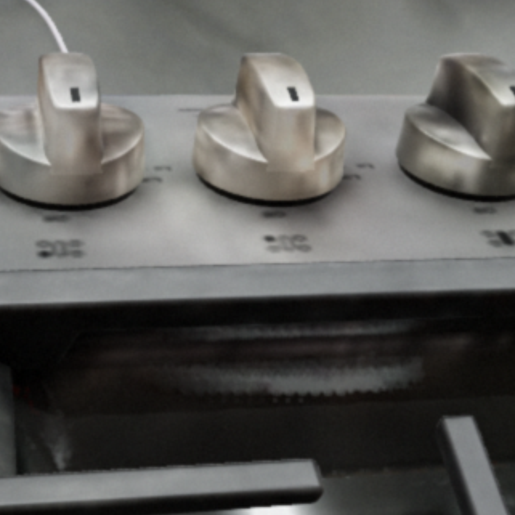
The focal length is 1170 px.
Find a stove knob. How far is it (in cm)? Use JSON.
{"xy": [71, 135], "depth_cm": 35.3}
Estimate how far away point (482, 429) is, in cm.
35.7
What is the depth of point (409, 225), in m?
0.373
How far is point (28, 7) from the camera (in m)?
1.991
